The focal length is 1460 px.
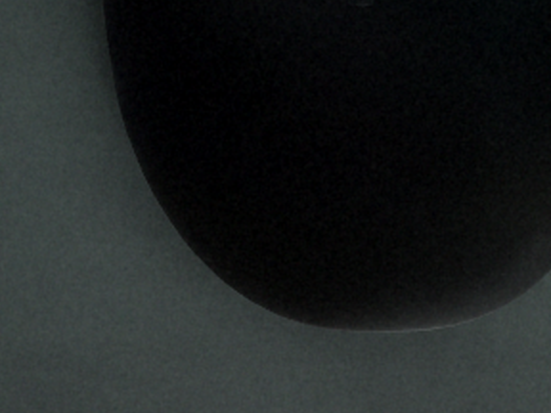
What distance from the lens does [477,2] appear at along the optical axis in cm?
17.0

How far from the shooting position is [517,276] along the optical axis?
0.686 feet

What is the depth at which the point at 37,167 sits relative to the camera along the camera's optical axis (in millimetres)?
231

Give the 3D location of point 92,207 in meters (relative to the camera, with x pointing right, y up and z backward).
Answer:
(-0.029, 0.000, -0.237)

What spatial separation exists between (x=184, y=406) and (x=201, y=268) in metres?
0.036

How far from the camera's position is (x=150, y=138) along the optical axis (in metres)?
0.199

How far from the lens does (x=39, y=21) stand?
0.212m

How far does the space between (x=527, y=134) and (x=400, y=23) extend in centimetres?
2.4

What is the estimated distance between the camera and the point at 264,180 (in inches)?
7.54

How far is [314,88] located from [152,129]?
1.10 inches

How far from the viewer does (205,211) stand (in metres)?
0.203

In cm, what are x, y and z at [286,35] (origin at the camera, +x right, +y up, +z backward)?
(0.1, 2.0, -17.5)

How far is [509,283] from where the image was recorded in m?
0.211

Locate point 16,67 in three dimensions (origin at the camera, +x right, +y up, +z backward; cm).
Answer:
(-3.8, 2.0, -21.8)

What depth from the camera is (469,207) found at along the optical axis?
0.625ft

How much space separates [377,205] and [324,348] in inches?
2.79

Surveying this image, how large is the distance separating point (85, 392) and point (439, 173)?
0.348 feet

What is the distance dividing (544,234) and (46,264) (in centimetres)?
8.8
